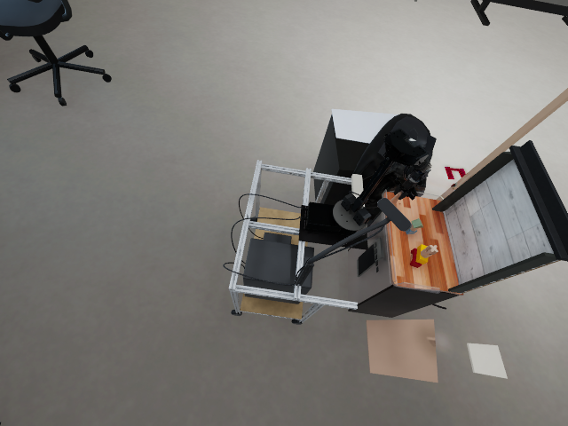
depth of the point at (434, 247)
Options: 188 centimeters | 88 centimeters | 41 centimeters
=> 88 centimeters
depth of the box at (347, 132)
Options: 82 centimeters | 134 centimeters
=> 134 centimeters
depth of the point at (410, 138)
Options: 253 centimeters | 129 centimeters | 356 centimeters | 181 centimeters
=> 129 centimeters
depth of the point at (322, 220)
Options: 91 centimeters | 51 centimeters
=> 91 centimeters
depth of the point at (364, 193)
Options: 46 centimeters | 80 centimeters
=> 80 centimeters
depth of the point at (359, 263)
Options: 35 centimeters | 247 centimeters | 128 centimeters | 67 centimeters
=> 128 centimeters
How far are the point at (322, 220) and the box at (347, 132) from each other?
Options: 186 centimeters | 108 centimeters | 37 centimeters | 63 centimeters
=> 63 centimeters
